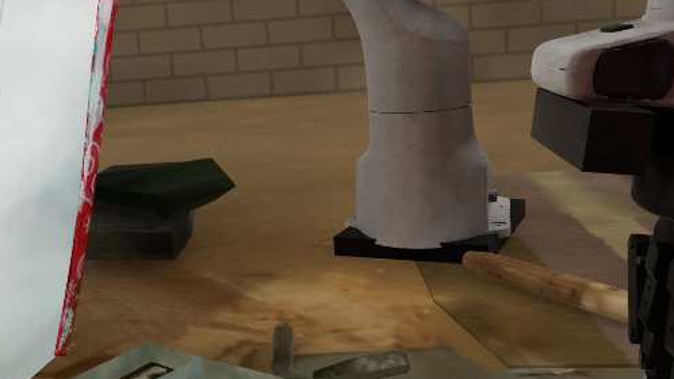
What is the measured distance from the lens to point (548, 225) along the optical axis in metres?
0.935

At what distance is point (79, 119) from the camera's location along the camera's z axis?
0.612 meters

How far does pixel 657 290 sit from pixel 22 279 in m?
0.458

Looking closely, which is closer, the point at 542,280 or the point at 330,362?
the point at 330,362

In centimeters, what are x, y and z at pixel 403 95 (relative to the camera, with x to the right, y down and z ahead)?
(6.8, -9.5, 80.1)

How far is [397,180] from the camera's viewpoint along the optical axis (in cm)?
82.2

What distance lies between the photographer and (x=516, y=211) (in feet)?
3.034

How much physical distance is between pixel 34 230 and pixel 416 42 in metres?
0.407

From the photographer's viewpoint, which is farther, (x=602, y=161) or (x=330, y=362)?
(x=330, y=362)

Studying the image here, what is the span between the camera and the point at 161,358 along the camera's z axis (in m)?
0.602

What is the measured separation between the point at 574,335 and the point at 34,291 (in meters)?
0.426

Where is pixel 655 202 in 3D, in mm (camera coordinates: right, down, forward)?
(140, 6, 352)

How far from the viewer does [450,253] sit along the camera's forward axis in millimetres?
813

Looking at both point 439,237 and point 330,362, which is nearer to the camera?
point 330,362

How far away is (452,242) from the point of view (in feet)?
2.662

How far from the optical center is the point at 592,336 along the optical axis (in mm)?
616

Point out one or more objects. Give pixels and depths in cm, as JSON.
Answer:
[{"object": "hammer", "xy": [600, 294], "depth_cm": 64.9}, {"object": "flat brown sheet", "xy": [509, 320], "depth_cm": 65.8}, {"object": "dark angular block", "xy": [179, 190], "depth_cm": 92.6}]

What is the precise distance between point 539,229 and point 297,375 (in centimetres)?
44.1
